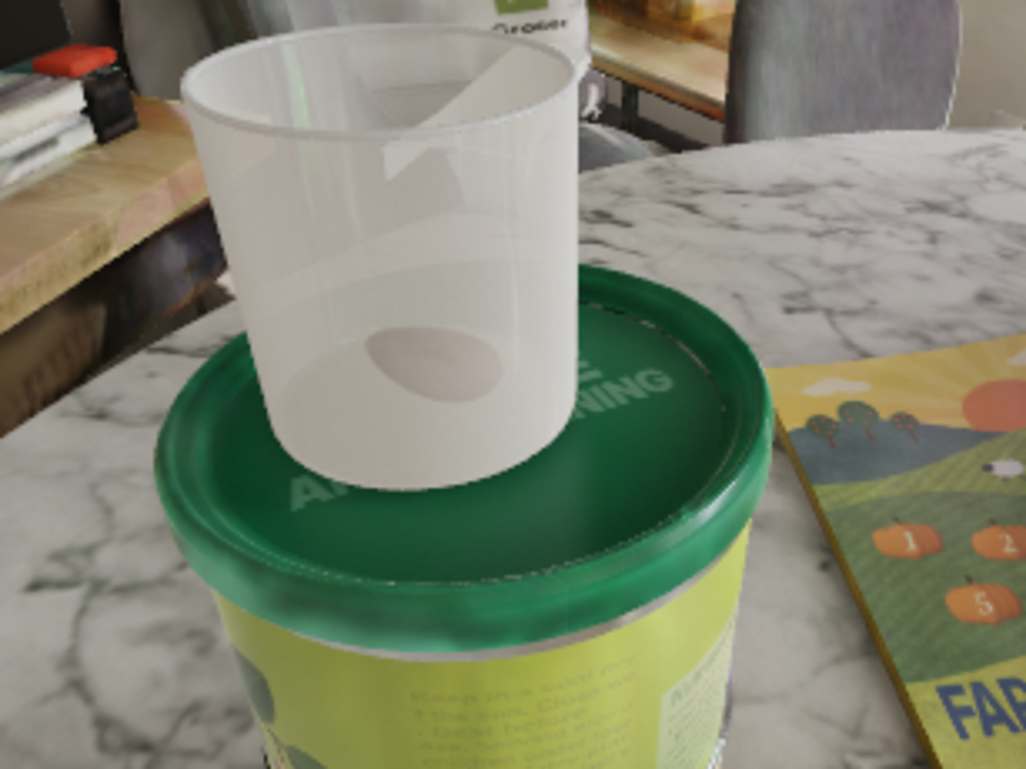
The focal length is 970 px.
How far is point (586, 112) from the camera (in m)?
1.515
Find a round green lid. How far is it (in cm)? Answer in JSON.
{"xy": [439, 573], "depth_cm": 11.5}
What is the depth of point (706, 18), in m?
1.809
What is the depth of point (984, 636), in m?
0.269
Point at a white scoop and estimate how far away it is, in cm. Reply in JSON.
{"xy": [466, 185], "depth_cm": 10.4}
